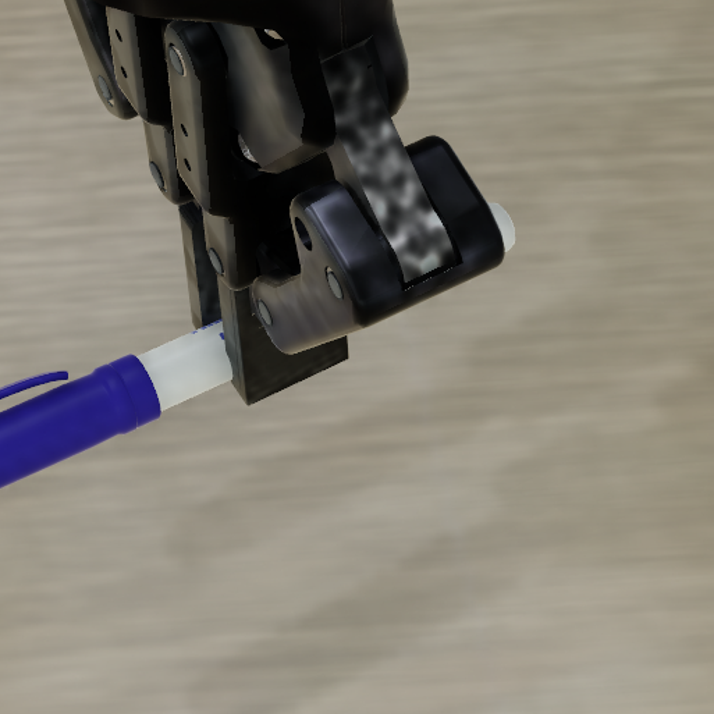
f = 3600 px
Q1. Say the depth of the marker located at (183, 355).
Options: 65 centimeters | 130 centimeters
A1. 65 centimeters

Q2. Estimate how far from the lens the spot at pixel (652, 615) is.
Options: 69 centimeters | 110 centimeters
A2. 69 centimeters

Q3. Could you estimate how far the spot at pixel (34, 0) is from the camera?
Options: 12 centimeters | 22 centimeters | 77 centimeters | 41 centimeters
A3. 77 centimeters

Q4. I'd like to know the distance between the spot at pixel (43, 216) and the marker located at (183, 355).
Options: 7 centimeters | 9 centimeters | 14 centimeters
A4. 9 centimeters

